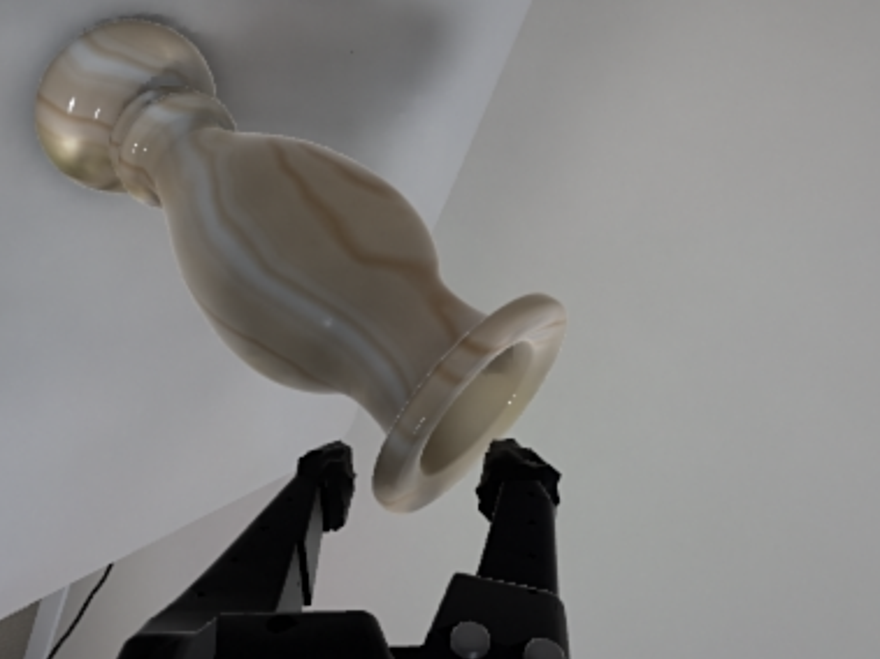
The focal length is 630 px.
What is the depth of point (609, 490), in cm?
76.3
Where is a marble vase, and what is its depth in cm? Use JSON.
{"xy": [145, 103], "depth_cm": 23.0}
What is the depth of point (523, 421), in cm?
82.5
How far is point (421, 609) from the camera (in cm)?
95.6
